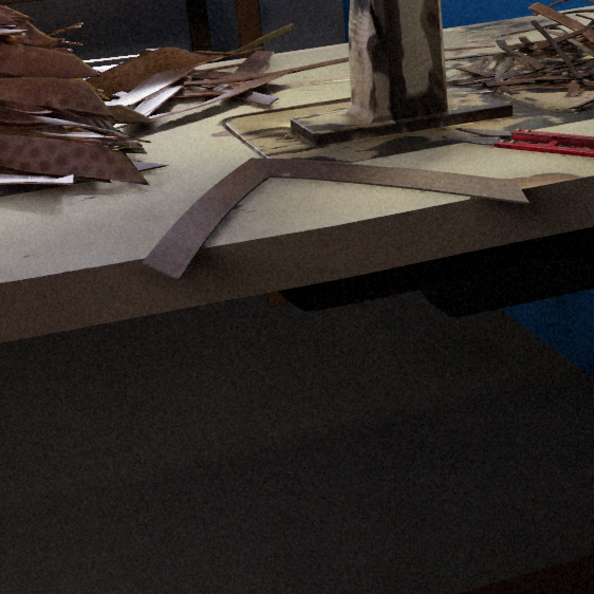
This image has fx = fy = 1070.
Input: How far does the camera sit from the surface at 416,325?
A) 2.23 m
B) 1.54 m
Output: A) 2.23 m
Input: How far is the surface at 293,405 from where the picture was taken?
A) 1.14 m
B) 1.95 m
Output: B) 1.95 m
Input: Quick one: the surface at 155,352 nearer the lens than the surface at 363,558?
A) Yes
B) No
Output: B) No
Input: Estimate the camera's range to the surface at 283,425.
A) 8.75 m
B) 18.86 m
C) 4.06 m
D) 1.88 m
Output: D) 1.88 m
